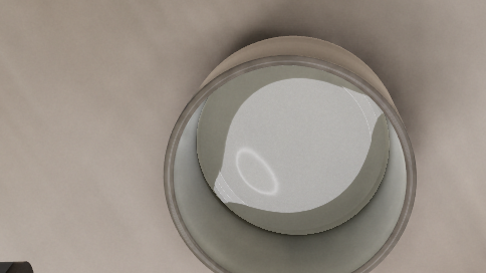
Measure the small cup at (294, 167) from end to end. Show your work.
True span: about 5.8 cm
Opposite edges: (201, 261), (381, 81)
Span in pixels = sqrt((381 - 201)^2 + (261 - 81)^2) = 255 px
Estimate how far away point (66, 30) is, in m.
0.240
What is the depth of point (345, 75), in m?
0.198
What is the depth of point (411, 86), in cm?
24.3
